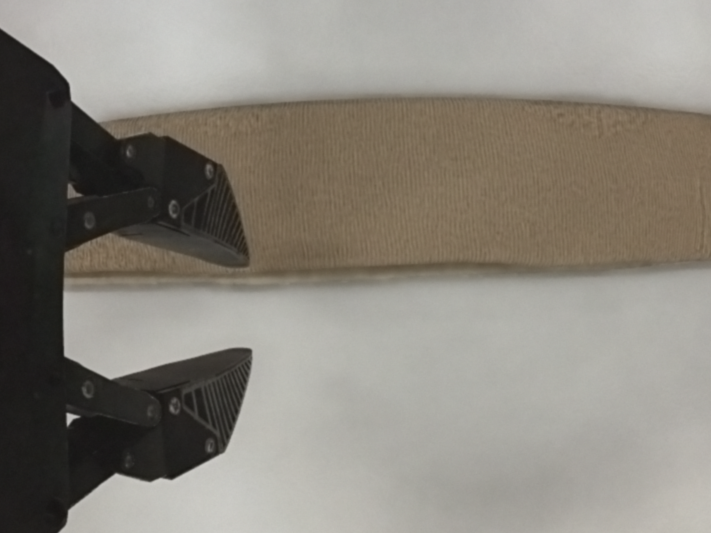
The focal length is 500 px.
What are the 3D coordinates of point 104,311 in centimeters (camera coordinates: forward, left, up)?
(25.3, 13.9, -2.4)

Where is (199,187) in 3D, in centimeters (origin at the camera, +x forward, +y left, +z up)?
(14.8, 4.8, 2.4)

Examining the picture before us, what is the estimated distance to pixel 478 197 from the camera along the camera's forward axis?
221mm

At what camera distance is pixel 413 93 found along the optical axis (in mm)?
237

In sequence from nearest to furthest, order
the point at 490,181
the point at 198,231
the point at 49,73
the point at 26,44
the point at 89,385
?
the point at 49,73
the point at 89,385
the point at 198,231
the point at 490,181
the point at 26,44

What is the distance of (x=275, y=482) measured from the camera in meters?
0.257

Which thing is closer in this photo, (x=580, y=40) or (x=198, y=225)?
(x=198, y=225)

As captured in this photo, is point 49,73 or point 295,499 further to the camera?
point 295,499

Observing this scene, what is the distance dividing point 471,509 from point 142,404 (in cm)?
20.9

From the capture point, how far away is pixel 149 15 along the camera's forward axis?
239mm

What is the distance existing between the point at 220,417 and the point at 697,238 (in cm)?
24.1

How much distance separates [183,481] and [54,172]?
238mm

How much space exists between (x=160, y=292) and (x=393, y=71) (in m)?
0.164

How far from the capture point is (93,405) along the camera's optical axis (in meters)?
0.097

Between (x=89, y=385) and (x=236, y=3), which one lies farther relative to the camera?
(x=236, y=3)

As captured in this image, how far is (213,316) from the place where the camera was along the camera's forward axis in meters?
0.250

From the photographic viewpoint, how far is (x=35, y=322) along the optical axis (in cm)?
6.8

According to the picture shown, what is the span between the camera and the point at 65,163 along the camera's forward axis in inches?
2.96

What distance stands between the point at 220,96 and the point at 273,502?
0.220 m

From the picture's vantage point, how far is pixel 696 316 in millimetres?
239

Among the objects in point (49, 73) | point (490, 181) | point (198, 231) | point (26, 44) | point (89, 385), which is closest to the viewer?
point (49, 73)

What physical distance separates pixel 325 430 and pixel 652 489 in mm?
204

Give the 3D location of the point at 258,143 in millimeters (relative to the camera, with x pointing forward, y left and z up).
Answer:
(227, 46, 57)
